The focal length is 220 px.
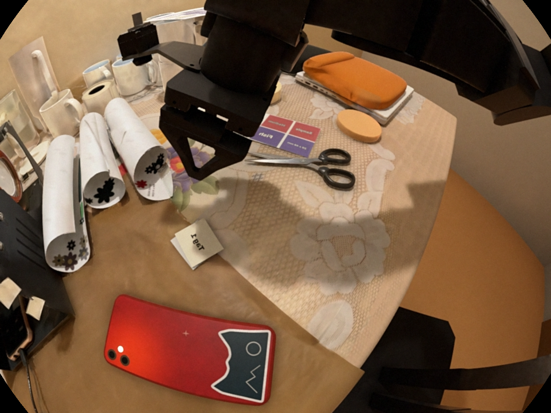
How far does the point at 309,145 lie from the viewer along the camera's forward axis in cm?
33.3

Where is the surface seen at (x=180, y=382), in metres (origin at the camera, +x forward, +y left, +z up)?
(0.137, 0.082, -0.153)

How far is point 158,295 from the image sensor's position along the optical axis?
19.0 centimetres

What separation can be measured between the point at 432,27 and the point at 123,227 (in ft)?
1.132

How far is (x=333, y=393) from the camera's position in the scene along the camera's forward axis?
5.92 inches

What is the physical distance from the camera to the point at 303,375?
16.1 centimetres

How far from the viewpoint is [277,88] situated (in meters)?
0.392

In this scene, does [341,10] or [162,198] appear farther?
[162,198]

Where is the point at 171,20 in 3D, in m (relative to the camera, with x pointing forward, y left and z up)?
(0.298, 0.208, 0.371)

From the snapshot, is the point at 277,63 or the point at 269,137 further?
the point at 269,137

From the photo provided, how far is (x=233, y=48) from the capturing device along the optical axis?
105 millimetres

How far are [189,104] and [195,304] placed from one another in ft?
0.574

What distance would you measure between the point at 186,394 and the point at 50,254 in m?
0.229

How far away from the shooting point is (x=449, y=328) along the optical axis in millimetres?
604

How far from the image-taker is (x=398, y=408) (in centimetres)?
34.2

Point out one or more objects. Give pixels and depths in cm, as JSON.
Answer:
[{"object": "white paper roll", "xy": [94, 158], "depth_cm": 22.2}, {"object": "phone", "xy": [153, 336], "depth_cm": 15.8}]

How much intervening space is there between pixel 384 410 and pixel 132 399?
25.48 inches

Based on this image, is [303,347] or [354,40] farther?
[303,347]
